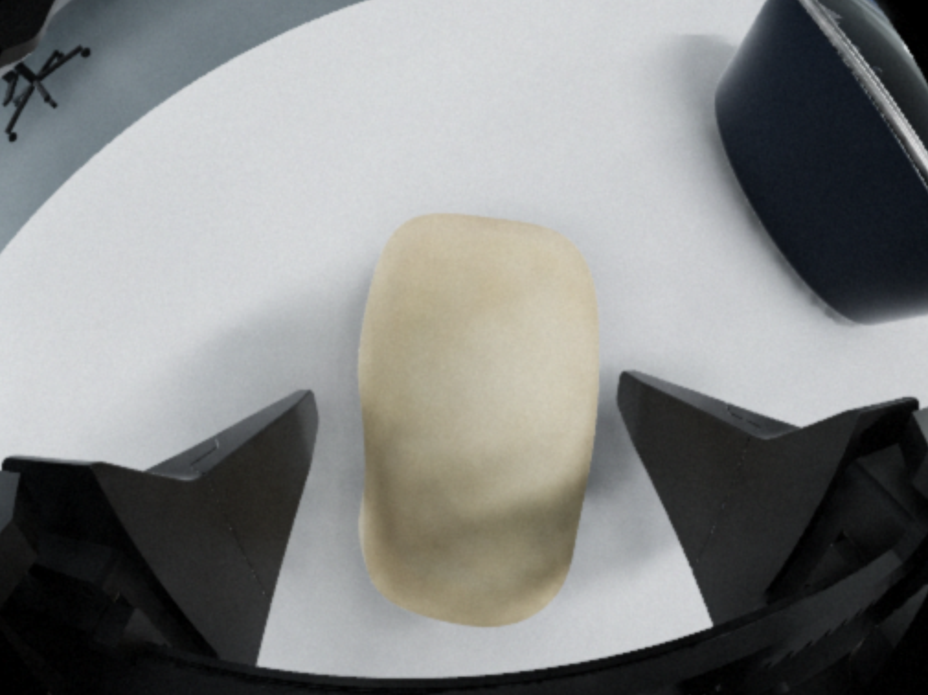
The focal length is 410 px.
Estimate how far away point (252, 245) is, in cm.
14.0
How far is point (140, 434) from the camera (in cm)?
13.3
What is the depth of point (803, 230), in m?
0.106
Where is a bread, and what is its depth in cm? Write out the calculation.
Pixel: (478, 311)
Opposite edges: (362, 420), (595, 420)
Span in the image = 595 − 362 = 233 px
Real span ≈ 5.6 cm
Depth = focal length × real span ÷ span in the image = 410 × 5.6 ÷ 233 = 9.9 cm
